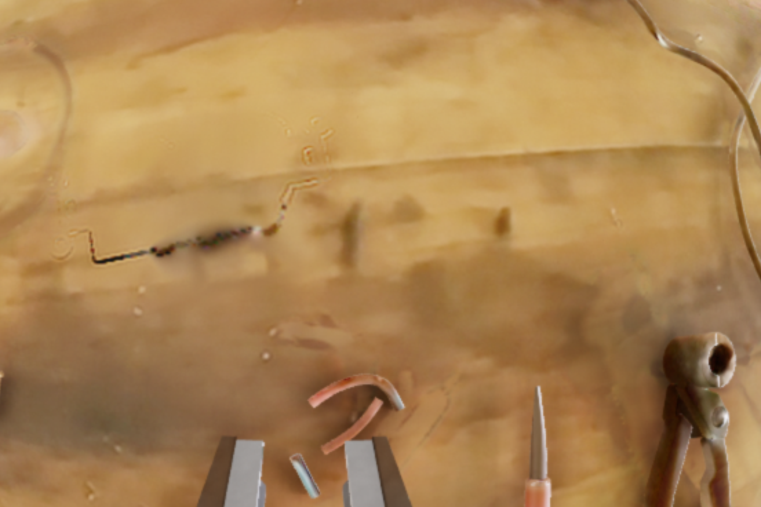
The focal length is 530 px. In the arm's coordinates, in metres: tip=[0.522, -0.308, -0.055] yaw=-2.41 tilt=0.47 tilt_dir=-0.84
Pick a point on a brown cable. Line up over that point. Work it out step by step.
Brown cable: at (732, 83)
Going straight down, the gripper lands at: (303, 456)
Error right in the picture ≈ 0.181 m
Error up in the picture ≈ 0.136 m
Picture right, in the arm's axes = (cos(yaw), sin(yaw)) = (cos(-2.41), sin(-2.41)) = (-0.744, -0.668)
Picture up, in the arm's axes = (-sin(yaw), cos(yaw)) = (0.668, -0.744)
Move = error right × picture right + error up × picture up = 0.181 × (-0.744, -0.668) + 0.136 × (0.668, -0.744) = (-0.044, -0.222) m
New position = tip + move = (0.522, -0.308) + (-0.044, -0.222) = (0.478, -0.530) m
Length of the move = √((-0.044)² + (-0.222)²) = 0.226 m
Lined up to begin with (within 0.02 m)? 0.226 ≥ 0.02, so no
